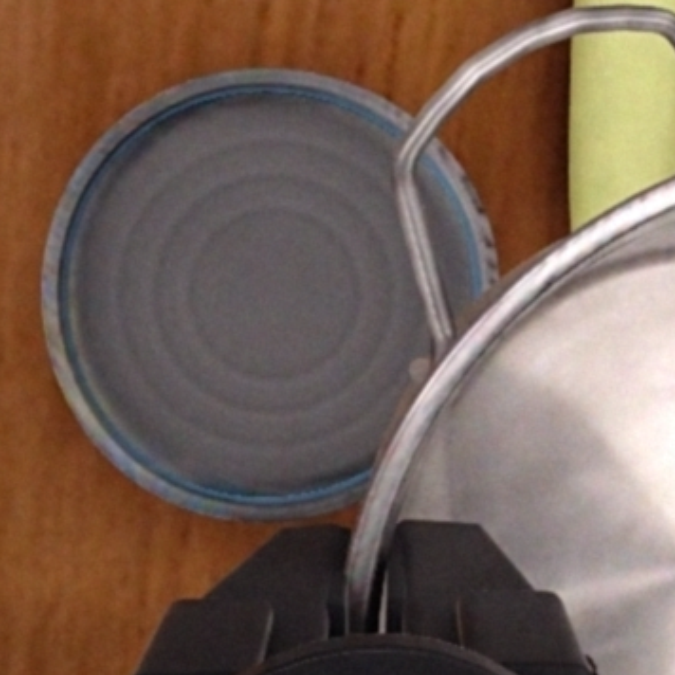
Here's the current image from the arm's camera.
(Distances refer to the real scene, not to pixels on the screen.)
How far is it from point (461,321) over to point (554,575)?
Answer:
3.6 cm.
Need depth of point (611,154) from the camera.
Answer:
23.3 cm.
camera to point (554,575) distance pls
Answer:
15.0 cm.
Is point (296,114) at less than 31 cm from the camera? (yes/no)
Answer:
Yes.
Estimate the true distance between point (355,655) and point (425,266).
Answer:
4.6 cm.
